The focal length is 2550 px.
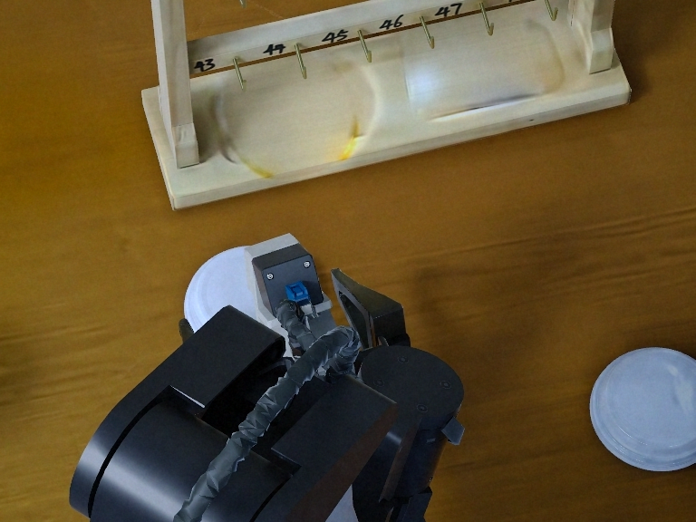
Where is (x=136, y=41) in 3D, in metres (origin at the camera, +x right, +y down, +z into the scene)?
(-0.139, -0.145, 1.681)

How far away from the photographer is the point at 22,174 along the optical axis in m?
1.63

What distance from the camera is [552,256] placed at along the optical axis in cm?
160.2

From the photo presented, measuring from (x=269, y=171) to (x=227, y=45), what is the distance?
0.335 ft

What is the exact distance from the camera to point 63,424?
1.54 metres

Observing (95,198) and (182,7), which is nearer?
(182,7)

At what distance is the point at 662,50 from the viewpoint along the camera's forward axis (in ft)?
5.51

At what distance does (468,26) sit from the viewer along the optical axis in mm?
1668

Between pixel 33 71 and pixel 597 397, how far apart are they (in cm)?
43.1

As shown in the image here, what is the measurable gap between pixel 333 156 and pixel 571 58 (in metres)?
0.17

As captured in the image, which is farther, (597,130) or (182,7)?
(597,130)

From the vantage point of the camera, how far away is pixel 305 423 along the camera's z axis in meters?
1.11

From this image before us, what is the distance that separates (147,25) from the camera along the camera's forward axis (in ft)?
5.54

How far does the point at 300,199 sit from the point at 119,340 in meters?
0.15

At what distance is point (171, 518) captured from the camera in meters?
1.07

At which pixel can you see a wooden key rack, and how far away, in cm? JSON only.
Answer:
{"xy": [400, 70], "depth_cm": 165.1}

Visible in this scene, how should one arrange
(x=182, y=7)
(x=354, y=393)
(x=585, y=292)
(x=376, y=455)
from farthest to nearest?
1. (x=585, y=292)
2. (x=182, y=7)
3. (x=376, y=455)
4. (x=354, y=393)

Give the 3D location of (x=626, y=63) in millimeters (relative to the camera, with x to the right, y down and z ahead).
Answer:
(183, -129, 1674)
